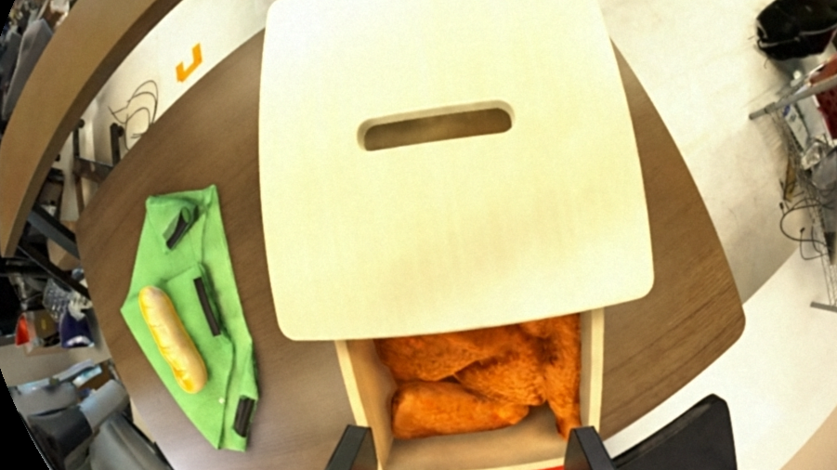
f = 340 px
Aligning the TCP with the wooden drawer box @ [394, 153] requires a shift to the left.
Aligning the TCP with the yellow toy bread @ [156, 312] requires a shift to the left.
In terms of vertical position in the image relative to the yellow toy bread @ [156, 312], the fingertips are further down.
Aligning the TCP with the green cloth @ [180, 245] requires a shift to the left.
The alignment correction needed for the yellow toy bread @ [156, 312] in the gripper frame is 26.0 centimetres to the left and 1.4 centimetres down.
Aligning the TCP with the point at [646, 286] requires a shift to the right.
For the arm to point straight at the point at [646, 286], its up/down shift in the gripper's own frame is 4.8 centimetres up.
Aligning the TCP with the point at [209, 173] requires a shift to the left.
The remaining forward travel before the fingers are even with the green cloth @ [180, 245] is 12.7 centimetres.
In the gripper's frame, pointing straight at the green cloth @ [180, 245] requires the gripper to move up.
